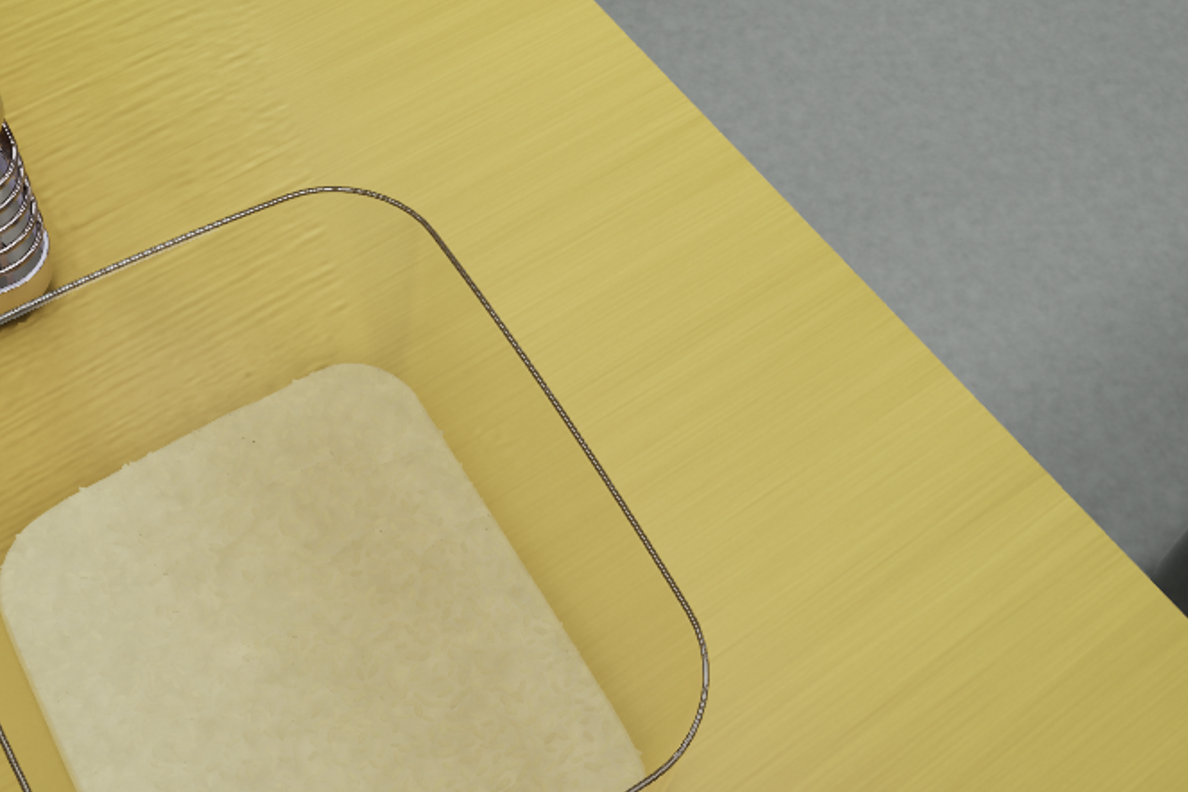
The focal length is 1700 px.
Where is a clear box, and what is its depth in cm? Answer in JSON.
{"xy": [257, 267], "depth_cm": 50.9}
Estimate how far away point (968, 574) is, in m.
0.57
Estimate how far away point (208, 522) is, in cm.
54.5
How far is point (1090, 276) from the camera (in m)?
1.55
